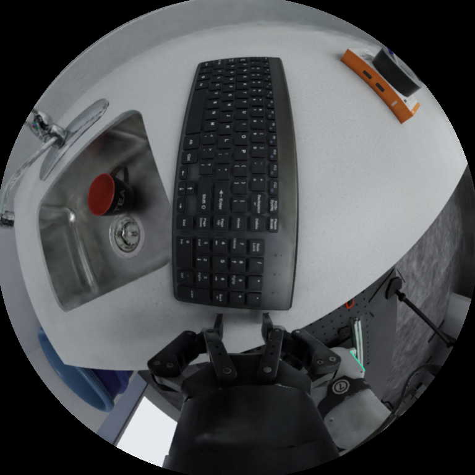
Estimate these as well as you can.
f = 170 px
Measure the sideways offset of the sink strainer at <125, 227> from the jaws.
29.6 cm left
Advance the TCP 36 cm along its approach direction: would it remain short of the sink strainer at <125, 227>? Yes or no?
no
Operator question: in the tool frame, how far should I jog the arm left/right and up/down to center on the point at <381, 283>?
38.2 cm right; 2.7 cm down
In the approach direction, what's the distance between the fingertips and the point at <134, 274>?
15.4 cm
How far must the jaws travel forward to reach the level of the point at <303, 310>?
0.7 cm
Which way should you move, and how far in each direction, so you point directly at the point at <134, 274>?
24.8 cm left; 0.8 cm up
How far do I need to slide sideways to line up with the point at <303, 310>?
7.8 cm right
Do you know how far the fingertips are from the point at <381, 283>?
40.7 cm
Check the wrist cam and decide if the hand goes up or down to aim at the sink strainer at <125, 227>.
up
